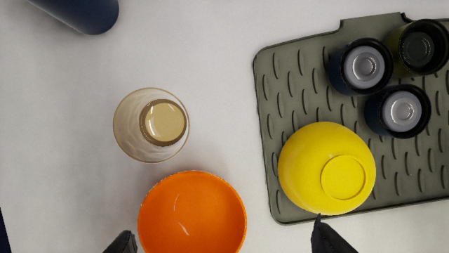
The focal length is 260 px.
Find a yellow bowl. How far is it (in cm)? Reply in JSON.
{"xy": [323, 176], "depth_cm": 27.4}
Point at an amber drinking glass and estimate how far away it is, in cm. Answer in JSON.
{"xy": [153, 139], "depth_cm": 31.3}
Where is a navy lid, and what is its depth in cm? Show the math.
Position in the image: (400, 109)
Endpoints: (397, 84), (397, 138)
Size in the image = 138 - 84 = 54 px
True size ~ 6.4 cm
Distance from the camera = focal length * true size / size in the image = 260 * 6.4 / 54 = 30.8 cm
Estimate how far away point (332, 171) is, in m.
0.278
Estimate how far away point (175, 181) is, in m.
0.308
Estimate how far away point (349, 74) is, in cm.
29.2
